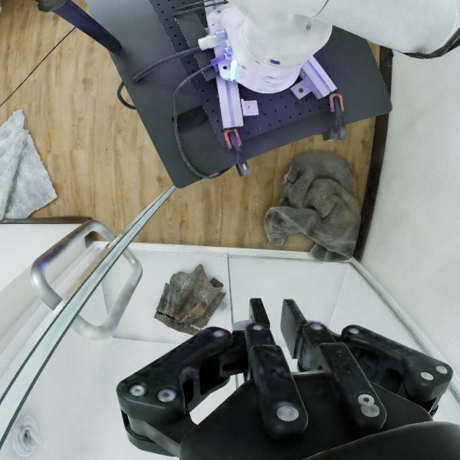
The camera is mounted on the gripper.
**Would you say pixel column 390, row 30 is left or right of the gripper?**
Right

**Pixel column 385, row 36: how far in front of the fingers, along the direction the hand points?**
Approximately 2.4 cm

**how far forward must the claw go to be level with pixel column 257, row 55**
Approximately 20.1 cm

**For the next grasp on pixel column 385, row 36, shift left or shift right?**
Right

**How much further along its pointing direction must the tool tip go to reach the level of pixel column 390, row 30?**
Approximately 1.4 cm

